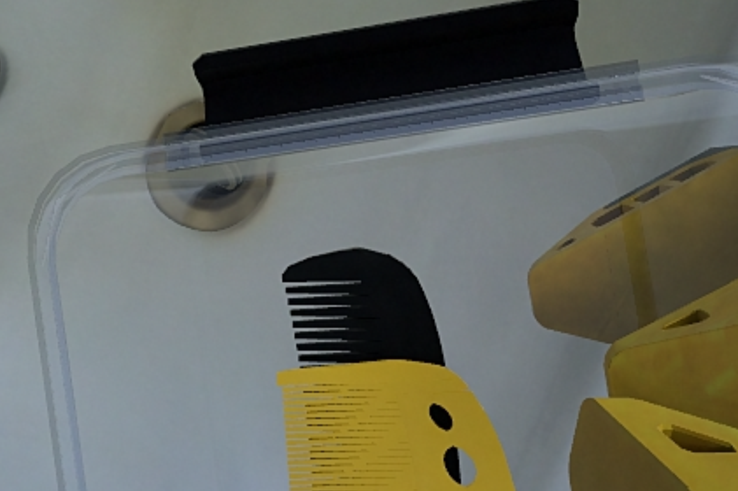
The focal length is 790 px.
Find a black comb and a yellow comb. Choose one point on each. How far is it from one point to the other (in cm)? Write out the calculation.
Black comb: at (379, 298), depth ≈ 19.5 cm
Yellow comb: at (405, 488), depth ≈ 19.1 cm
Offset in the image plane ≈ 4.5 cm
Depth offset = 19.5 - 19.1 = 0.4 cm
Straight-line distance = √(offset in the image plane² + depth offset²) = √(4.5² + 0.4²) = 4.5 cm
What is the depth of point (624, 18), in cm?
31.6
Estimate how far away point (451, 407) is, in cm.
18.9
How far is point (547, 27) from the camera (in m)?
0.143
